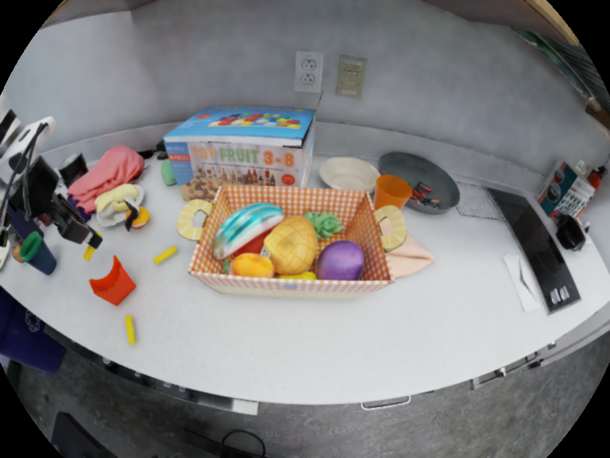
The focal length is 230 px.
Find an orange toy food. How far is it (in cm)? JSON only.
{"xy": [141, 216], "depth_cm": 41.4}
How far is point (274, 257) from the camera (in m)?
0.329
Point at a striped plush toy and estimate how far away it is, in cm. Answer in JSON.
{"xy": [233, 230], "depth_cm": 31.7}
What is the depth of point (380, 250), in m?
0.320
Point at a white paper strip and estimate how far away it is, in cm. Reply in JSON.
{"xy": [525, 287], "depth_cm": 37.3}
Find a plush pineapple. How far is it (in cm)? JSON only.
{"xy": [292, 258], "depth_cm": 31.8}
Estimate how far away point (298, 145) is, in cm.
35.4
